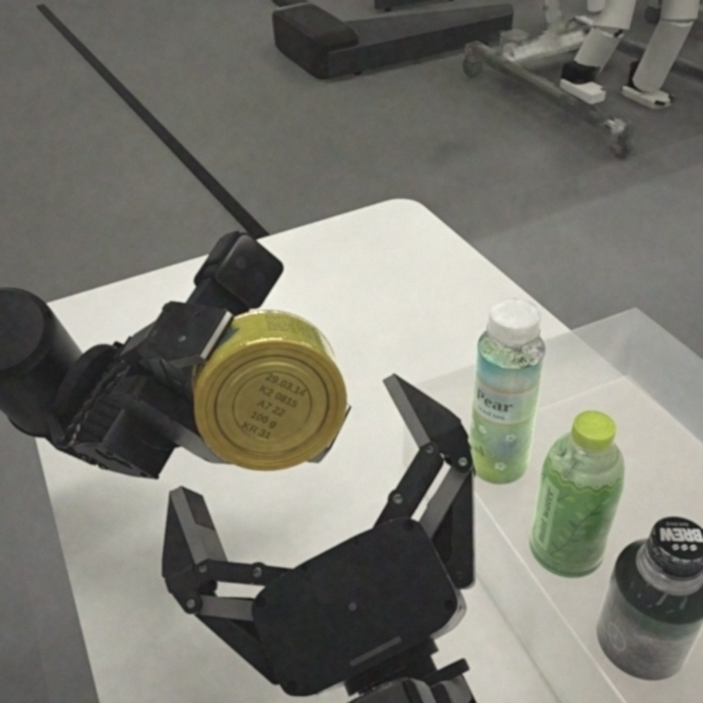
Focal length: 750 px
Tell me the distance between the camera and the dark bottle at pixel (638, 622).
50.1 cm
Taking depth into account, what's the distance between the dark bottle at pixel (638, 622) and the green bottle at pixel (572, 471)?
10.7 cm
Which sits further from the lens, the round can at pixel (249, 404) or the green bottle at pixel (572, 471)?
the green bottle
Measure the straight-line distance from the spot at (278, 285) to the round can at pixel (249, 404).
59.8 cm
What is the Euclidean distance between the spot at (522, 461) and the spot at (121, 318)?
51.4 cm
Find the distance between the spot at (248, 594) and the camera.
61.8 cm
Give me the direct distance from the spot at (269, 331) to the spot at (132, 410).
13.7 cm
